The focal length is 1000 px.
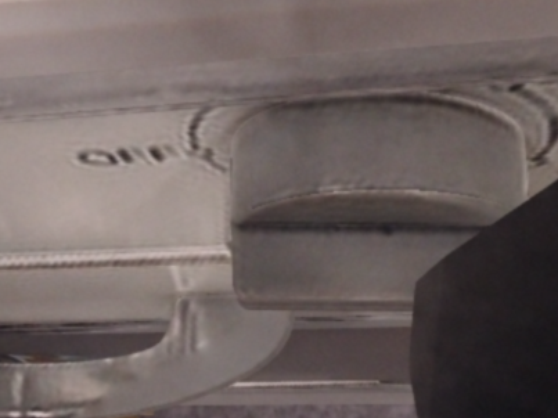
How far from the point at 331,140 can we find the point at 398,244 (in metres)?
0.02

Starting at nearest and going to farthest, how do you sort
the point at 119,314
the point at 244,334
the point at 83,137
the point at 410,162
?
the point at 410,162 → the point at 83,137 → the point at 244,334 → the point at 119,314

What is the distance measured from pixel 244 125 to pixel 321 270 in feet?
0.07

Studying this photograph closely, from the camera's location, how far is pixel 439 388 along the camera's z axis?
3.58 inches

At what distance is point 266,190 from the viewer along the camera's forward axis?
0.411 feet

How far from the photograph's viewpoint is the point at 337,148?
0.396 feet

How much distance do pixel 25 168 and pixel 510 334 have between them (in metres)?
0.10

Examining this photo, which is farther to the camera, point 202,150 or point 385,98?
point 202,150

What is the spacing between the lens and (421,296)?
101mm

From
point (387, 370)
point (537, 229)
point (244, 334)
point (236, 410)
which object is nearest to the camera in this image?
point (537, 229)

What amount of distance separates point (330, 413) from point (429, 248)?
0.59 meters

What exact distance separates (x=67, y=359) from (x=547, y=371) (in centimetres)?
32.4

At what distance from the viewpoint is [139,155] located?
0.15m

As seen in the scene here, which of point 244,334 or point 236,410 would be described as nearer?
point 244,334

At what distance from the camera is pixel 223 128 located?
137mm

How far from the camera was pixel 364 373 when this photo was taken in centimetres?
39.4

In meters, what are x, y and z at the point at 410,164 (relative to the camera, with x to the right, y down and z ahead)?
(0.016, -0.005, 0.119)

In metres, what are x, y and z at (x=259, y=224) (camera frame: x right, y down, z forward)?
(-0.003, 0.002, 0.134)

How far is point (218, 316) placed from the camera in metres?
0.23

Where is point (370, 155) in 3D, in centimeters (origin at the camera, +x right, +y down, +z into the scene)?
(1.1, -0.6, 12.0)

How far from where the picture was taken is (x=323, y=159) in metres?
0.12

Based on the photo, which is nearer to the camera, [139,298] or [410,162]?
[410,162]

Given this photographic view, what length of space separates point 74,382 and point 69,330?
4.6 centimetres
